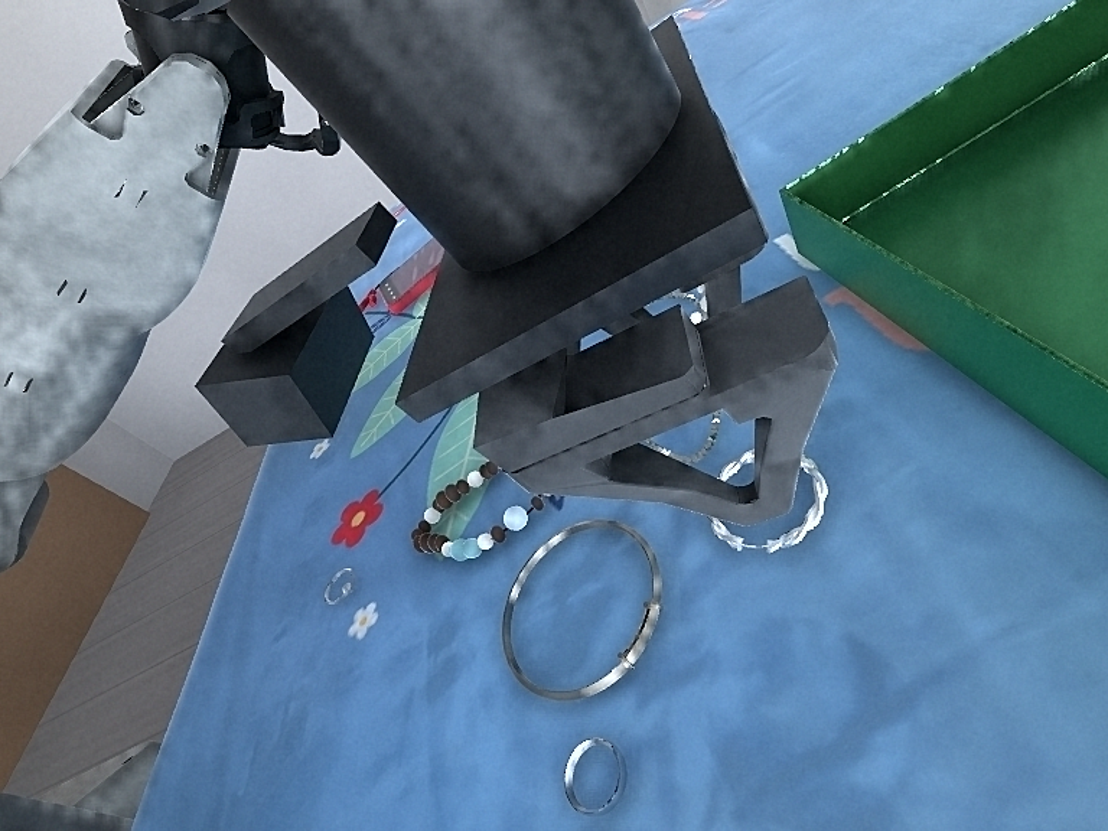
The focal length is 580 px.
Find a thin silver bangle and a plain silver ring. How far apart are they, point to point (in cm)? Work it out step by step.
Thin silver bangle: pixel (638, 644), depth ≈ 19.2 cm
Plain silver ring: pixel (589, 742), depth ≈ 18.1 cm
Difference in the image plane ≈ 3.1 cm
Depth difference = 19.2 - 18.1 = 1.1 cm
Distance = √(difference in the image plane² + depth difference²) = √(3.1² + 1.1²) = 3.3 cm
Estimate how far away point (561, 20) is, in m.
0.086
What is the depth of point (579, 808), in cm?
17.0
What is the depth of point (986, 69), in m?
0.246
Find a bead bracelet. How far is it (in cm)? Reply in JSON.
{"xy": [426, 541], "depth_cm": 27.8}
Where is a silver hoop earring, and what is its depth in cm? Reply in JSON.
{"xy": [812, 521], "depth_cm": 18.9}
